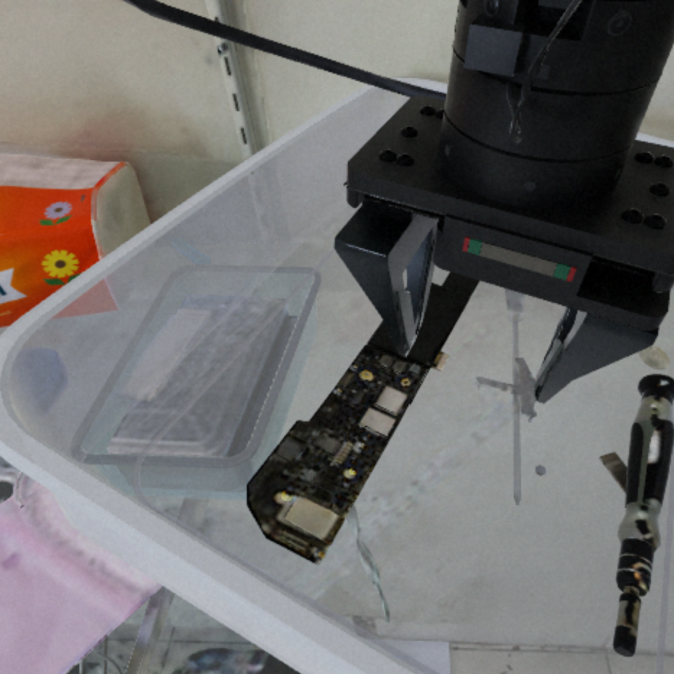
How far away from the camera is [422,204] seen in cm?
16.8

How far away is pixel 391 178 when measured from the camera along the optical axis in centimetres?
17.0

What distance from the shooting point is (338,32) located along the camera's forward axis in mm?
392

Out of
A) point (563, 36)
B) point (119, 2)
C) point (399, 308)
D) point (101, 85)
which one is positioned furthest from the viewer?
point (101, 85)

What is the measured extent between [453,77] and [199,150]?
35.1cm

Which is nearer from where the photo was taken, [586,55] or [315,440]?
[586,55]

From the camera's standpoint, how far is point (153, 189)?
1.619ft

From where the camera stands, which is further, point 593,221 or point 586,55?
point 593,221

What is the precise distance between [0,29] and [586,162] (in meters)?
0.454

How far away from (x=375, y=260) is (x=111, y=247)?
0.961 feet

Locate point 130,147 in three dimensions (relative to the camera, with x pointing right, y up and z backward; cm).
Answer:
(-17.2, 15.9, -46.9)

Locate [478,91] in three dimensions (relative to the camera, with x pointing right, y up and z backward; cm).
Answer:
(3.8, 6.6, -14.7)

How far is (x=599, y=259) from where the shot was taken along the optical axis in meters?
0.160

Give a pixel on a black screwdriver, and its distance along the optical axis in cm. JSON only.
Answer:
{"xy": [648, 498], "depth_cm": 24.1}

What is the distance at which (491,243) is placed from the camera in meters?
0.164

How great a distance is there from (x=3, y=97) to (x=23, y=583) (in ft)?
1.237

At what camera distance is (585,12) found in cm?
12.6

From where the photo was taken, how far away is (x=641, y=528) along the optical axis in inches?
9.07
